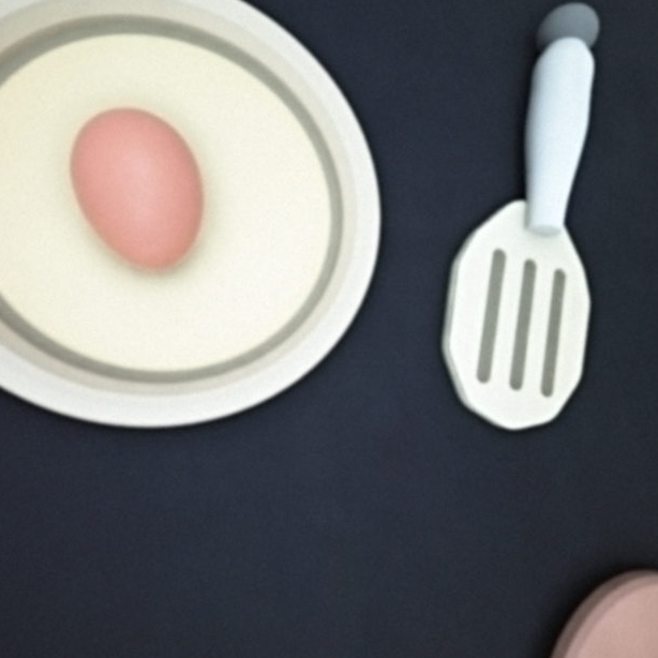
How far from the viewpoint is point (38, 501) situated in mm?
111

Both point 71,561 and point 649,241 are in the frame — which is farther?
point 649,241

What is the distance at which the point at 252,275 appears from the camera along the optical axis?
0.422ft

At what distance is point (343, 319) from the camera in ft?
0.422

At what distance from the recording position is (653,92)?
20.4 centimetres

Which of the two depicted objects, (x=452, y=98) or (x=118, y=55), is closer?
(x=118, y=55)

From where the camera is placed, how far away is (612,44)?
0.198 metres

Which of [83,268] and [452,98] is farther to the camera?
[452,98]

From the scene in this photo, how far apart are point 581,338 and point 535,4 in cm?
14.8

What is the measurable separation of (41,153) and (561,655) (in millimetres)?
233

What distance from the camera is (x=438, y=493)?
0.493 ft

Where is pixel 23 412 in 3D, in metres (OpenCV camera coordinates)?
(-0.083, 0.022, 0.112)

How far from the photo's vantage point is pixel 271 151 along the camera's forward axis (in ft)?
0.439

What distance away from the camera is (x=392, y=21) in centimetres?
15.9

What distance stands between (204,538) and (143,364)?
2.17 inches

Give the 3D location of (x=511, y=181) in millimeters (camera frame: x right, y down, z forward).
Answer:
(75, -61, 172)

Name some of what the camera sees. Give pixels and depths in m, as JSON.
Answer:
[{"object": "egg", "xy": [156, 192], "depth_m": 0.094}]

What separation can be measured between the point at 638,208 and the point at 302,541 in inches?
8.14
